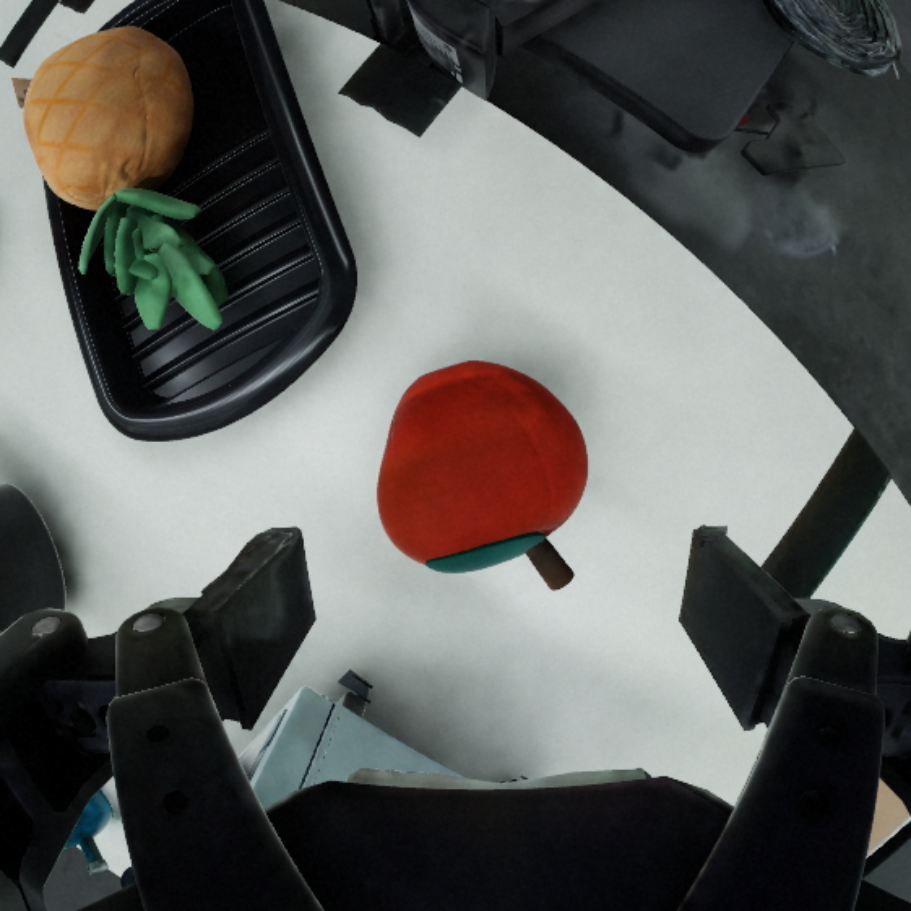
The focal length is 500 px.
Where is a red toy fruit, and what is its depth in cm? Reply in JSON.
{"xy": [483, 476], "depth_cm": 15.5}
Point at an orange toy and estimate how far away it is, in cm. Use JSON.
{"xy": [120, 82], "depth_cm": 12.1}
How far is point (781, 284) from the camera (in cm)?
93.1
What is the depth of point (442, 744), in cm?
27.6
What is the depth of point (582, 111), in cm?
84.2
